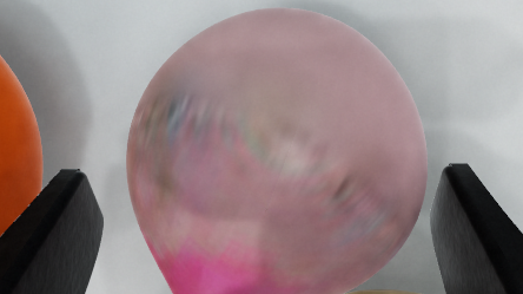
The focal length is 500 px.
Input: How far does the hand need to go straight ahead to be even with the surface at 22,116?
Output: 0.4in forward.
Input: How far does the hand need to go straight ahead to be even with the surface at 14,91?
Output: 0.5in forward.
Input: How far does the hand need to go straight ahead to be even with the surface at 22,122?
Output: 0.3in forward.
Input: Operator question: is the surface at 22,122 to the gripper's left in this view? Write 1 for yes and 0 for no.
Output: 1
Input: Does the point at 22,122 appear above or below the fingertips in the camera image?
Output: The point at 22,122 appears above the fingertips in the camera image.
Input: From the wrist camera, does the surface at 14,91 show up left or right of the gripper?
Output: Left, that's it.
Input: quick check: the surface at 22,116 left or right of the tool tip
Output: Left.
